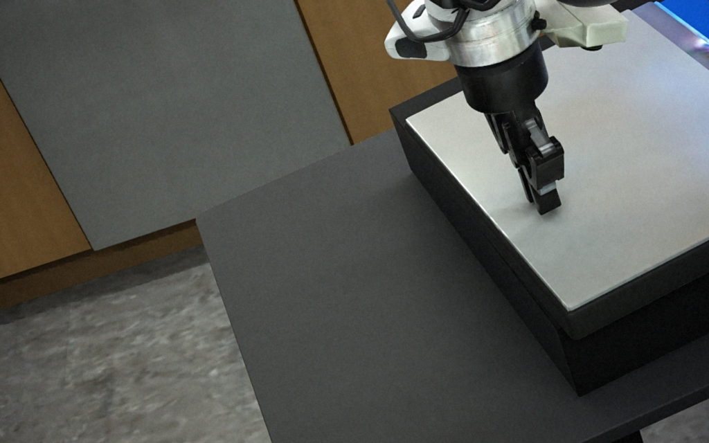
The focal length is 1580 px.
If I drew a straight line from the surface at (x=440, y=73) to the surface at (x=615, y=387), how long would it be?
Roughly 5.1 feet.
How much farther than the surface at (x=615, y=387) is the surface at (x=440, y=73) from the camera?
Roughly 4.9 feet.
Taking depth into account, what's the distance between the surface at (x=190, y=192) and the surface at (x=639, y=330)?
Roughly 5.5 feet.
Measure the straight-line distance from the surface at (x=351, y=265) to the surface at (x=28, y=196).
Roughly 4.7 feet.
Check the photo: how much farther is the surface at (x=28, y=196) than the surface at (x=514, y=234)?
Roughly 5.1 feet.
